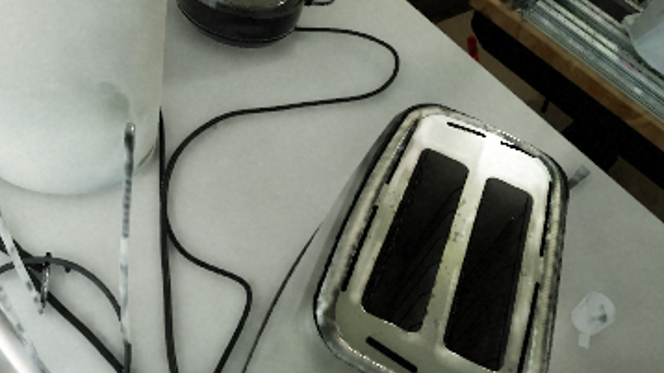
<question>whether the silver toaster at (436, 206) is farther from the viewer than the small scoop at (592, 307)
Answer yes or no.</question>
<answer>no</answer>
<question>Estimate how far from the lens the point at (536, 368) is. Answer in centimetres.</question>
<answer>31.3 cm</answer>
<question>In three-dimensional space, how far apart are the small scoop at (592, 307) and the silver toaster at (436, 206), in centimetres?</question>
<answer>25.0 cm</answer>
<question>Identify the one closer to the camera: the point at (67, 284) or the point at (238, 102).</question>
<answer>the point at (67, 284)</answer>
<question>Please identify which of the point at (306, 125) and the point at (110, 242) is nearest the camera.</question>
<answer>the point at (110, 242)</answer>
<question>From this vantage point, how far off is the point at (408, 71), in centimetres?</question>
<answer>74.8 cm</answer>
<question>Where along the depth axis is the point at (208, 52), counting from the camera, in centimetres?</question>
<answer>67.3 cm</answer>
<question>For the log: distance between the point at (208, 52) and the point at (306, 125), in centimetres?</question>
<answer>14.4 cm</answer>
